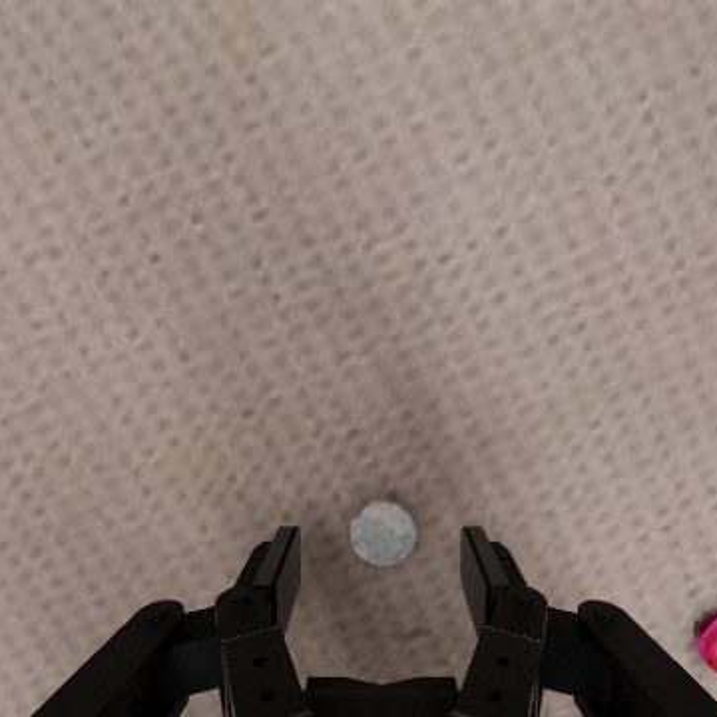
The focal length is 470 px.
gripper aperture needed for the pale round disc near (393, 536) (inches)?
About 1.1 in.

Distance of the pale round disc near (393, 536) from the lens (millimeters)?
198 mm.

